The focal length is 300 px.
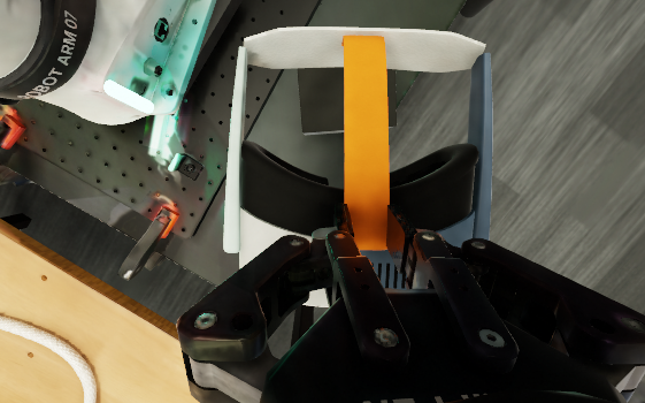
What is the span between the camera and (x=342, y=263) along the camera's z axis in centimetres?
9.9

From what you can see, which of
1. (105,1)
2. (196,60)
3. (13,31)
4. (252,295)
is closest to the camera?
(252,295)

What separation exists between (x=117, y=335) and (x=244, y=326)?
49.1 centimetres

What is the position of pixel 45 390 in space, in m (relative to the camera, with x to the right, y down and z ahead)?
(-0.436, 0.298, 0.456)

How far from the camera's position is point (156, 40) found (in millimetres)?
292

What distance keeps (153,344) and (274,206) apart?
41.3 centimetres

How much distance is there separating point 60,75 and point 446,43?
0.28 m

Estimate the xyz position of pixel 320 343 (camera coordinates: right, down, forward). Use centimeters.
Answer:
(-0.1, 3.7, 7.6)

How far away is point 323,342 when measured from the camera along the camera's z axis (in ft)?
0.25

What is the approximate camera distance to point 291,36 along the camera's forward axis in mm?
177

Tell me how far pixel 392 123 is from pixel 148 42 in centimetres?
26.1

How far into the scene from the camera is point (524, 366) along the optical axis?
0.07 m

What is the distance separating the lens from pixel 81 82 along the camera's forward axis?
244mm

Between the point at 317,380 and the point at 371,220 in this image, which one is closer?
the point at 317,380

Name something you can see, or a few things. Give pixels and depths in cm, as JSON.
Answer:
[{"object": "white rope", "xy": [90, 388], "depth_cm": 44.2}]

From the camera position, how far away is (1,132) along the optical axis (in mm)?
358

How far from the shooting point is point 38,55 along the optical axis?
20.0 centimetres

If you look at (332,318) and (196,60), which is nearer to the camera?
(332,318)
